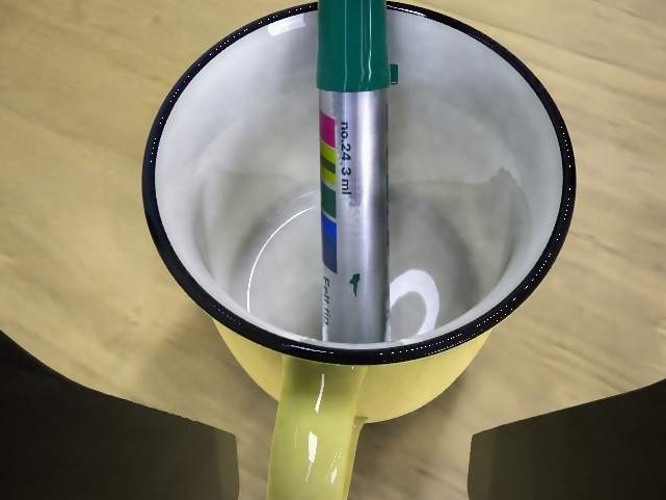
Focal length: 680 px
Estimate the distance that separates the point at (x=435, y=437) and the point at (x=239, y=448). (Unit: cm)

Around 6.0 cm.

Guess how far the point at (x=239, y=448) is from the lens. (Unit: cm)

It's roughly 20.8 cm from the lens.

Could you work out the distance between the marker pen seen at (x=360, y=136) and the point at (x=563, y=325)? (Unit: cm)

Estimated: 10.5 cm.

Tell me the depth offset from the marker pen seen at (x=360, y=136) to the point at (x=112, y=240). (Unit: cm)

7.5 cm more distance.

